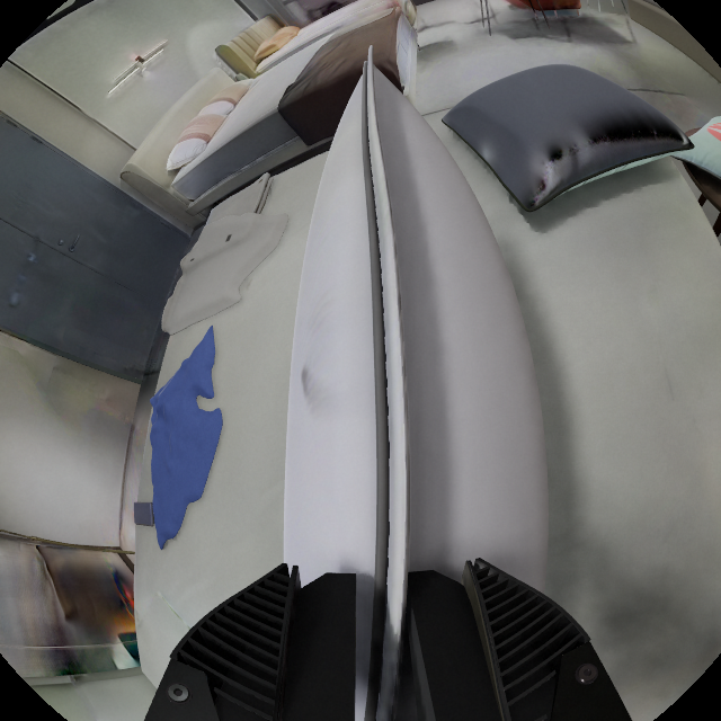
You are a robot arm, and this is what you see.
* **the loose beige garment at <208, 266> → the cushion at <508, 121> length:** 93 cm
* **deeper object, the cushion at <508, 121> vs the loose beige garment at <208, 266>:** the loose beige garment
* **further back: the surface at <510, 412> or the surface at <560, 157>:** the surface at <560, 157>
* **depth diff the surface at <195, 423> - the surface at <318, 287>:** 57 cm
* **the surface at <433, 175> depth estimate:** 15 cm
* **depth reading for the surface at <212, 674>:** 4 cm
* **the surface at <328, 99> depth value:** 136 cm
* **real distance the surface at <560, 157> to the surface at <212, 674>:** 58 cm
